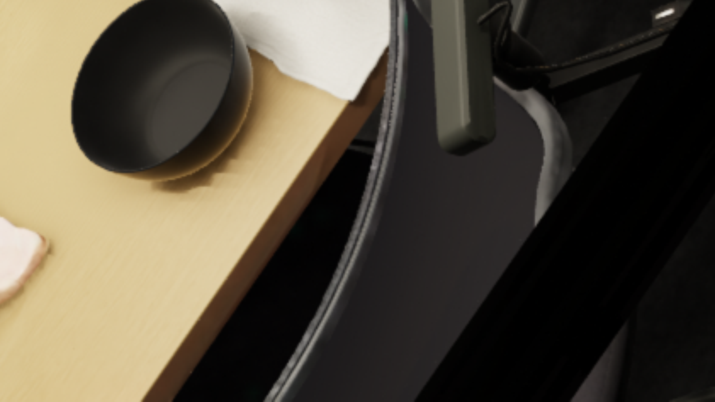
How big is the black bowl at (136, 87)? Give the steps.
True size ≈ 16.9 cm
Opposite edges: (91, 161), (231, 22)
Size in pixels = √((231 − 91)² + (161 − 22)²) = 197 px
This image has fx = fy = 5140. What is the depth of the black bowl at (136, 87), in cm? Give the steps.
Distance = focal length × true size / size in pixels = 5140 × 16.9 / 197 = 440.9 cm
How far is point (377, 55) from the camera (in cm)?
430.5
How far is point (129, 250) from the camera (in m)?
4.382
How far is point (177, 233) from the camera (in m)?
4.357
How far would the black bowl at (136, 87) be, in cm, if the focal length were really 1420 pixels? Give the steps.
Distance = focal length × true size / size in pixels = 1420 × 16.9 / 197 = 121.8 cm
